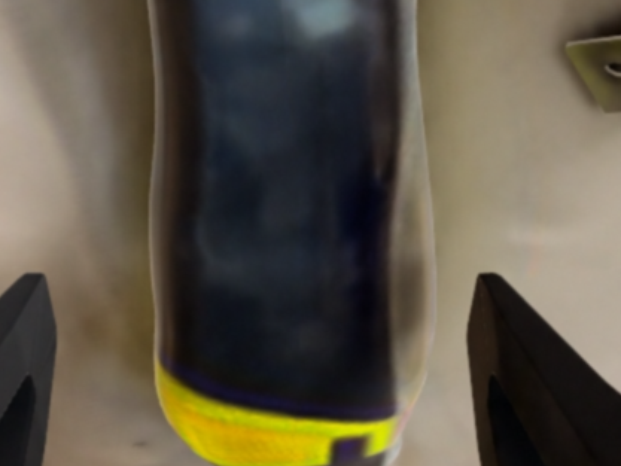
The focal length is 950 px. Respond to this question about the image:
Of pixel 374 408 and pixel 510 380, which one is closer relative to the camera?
pixel 510 380

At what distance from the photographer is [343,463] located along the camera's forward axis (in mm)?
178

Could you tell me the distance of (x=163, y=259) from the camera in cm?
15.2

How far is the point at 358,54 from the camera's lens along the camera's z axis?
0.119 meters

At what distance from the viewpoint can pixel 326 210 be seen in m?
0.138

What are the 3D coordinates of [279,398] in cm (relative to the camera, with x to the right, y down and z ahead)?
(-0.5, 2.8, 16.2)

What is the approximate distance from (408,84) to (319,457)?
79 millimetres

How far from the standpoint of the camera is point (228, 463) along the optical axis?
0.174m

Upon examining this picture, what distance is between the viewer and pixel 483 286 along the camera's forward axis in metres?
0.136

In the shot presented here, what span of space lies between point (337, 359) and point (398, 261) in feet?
0.074

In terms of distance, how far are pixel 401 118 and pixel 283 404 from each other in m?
0.059

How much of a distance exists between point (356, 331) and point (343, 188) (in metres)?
0.031

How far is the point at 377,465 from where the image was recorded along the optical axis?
187 mm

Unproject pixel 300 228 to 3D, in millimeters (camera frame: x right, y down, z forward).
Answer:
(-2, -1, 141)

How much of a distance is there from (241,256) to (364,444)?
49 mm

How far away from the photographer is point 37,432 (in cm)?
13.4

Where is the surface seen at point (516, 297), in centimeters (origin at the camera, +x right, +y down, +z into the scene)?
(2.8, 0.9, 13.1)

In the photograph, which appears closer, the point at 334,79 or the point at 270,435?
the point at 334,79

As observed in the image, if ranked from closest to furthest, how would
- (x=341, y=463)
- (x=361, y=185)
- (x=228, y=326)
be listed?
(x=361, y=185) < (x=228, y=326) < (x=341, y=463)

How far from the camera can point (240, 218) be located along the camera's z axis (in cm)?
14.0

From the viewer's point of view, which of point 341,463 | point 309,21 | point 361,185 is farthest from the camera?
point 341,463

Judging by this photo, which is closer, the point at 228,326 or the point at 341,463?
the point at 228,326

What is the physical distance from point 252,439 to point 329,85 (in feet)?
0.240
